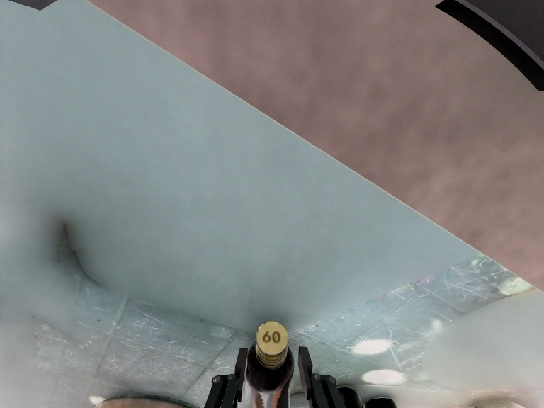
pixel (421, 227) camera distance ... 145 mm
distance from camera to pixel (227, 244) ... 153 mm
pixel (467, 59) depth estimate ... 702 mm
